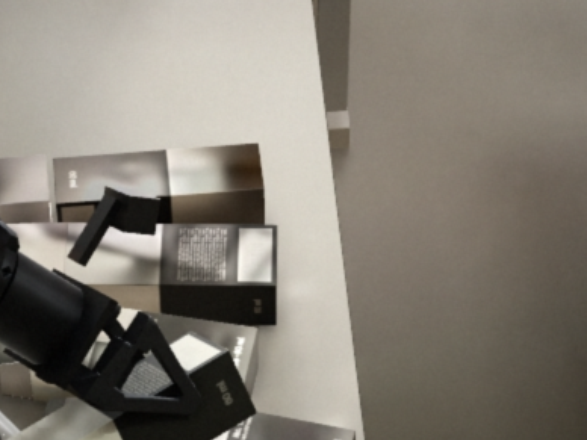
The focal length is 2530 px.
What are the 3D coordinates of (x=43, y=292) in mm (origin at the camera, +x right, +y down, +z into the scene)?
(-159, 46, 1605)

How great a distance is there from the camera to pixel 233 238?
6.519 ft

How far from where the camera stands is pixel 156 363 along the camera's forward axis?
168.9 cm

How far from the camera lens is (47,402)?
1.919 meters

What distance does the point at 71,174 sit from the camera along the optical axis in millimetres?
2012

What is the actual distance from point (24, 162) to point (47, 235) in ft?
0.227

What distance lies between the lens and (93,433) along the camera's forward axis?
1.630 meters

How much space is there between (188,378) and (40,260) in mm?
358

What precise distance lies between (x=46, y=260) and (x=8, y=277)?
383 mm

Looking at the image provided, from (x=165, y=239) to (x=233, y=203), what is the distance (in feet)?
0.217

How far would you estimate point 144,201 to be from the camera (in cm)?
163.0

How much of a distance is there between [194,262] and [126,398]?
0.365 m

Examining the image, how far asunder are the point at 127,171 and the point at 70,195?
0.168 ft

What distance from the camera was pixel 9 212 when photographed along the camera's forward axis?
78.72 inches

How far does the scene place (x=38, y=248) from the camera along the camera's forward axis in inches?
77.96

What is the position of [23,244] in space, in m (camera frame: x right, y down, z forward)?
(-0.212, 0.019, 1.984)

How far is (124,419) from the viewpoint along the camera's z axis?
1.638 metres

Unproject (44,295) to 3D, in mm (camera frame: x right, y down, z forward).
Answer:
(-158, 48, 1605)
